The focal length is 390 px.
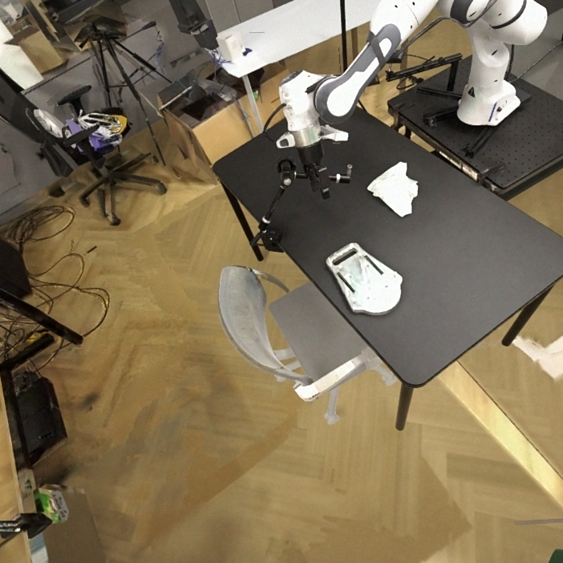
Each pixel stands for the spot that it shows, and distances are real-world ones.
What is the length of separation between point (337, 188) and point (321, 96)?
22.69 inches

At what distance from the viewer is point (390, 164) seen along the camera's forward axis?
5.081 feet

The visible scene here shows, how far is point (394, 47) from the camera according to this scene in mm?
959

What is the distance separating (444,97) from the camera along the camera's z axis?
1649 millimetres

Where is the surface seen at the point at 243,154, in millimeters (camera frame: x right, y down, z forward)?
(-169, -569, 1769)

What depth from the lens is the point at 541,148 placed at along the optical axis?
1414 millimetres

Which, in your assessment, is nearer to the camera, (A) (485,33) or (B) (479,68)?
(A) (485,33)

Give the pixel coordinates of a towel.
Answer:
[396, 192]

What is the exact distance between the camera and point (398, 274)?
1289mm

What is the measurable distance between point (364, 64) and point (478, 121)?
72.6 cm

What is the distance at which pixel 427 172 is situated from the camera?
1490 mm

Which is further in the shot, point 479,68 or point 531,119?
point 531,119

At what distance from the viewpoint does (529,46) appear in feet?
5.68

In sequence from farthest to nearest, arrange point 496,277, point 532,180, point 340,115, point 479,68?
point 532,180, point 479,68, point 496,277, point 340,115

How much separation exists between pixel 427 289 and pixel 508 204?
43.5 cm

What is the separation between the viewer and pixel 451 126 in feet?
5.12

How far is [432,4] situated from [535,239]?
0.75 meters

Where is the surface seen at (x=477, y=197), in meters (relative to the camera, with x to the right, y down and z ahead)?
(0.687, -0.293, 1.381)
